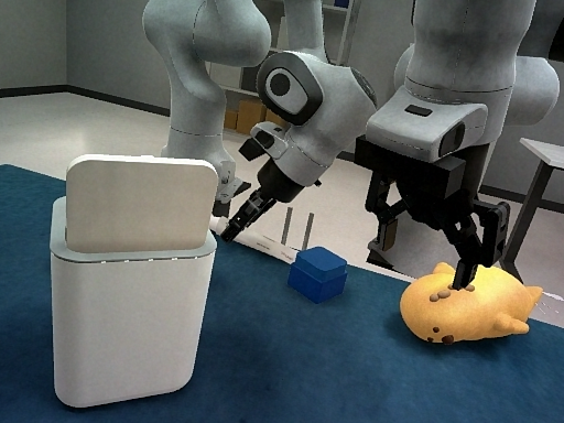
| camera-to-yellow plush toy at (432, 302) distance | 22 in |
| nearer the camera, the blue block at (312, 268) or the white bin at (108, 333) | the white bin |
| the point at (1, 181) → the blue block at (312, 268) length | 25 in |
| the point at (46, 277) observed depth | 23 in |
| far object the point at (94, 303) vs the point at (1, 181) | the point at (1, 181) |
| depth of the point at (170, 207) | 14 in |
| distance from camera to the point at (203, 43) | 32 in |
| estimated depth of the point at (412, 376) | 21 in |
